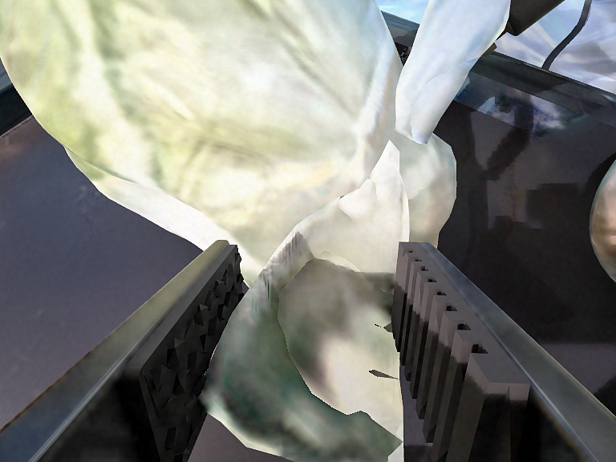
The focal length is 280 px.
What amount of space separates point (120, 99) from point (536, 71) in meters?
0.32

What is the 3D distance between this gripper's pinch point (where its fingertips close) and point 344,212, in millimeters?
22

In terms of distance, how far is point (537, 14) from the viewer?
0.13m

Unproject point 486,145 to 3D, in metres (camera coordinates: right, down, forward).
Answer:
(0.160, -0.076, 0.255)

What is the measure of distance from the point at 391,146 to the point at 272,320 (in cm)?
5.7

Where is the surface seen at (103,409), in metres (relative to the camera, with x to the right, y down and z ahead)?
(-0.021, 0.018, 0.029)

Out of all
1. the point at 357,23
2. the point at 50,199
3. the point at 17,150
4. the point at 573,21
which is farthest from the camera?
the point at 573,21

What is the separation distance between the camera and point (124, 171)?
0.10 metres

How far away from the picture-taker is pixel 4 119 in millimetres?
279

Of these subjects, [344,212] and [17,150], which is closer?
[344,212]

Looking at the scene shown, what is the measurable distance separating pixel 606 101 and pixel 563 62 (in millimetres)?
94

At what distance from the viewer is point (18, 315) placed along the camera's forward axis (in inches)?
8.11

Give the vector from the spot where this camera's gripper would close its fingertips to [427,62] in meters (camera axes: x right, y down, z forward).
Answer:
(0.031, -0.062, 0.011)

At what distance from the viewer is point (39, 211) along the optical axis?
0.24 metres

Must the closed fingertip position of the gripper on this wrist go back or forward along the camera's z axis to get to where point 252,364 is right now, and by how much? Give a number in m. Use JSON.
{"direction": "back", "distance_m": 0.019}

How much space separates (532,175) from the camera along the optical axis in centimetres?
24.0

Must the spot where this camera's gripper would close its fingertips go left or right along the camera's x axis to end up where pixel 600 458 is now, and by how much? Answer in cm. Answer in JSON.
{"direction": "right", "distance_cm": 2.0}

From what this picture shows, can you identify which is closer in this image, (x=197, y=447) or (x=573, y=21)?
(x=197, y=447)

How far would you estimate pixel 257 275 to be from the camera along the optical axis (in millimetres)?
143

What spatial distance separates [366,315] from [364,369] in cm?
1.3

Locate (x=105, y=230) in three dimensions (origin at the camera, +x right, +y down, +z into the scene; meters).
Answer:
(-0.166, 0.000, 0.233)

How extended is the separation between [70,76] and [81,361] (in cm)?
9.7

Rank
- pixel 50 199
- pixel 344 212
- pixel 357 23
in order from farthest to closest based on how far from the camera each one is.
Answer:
1. pixel 50 199
2. pixel 357 23
3. pixel 344 212

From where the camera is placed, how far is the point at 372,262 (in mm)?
77

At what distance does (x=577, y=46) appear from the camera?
0.30 metres

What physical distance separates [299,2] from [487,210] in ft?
0.68
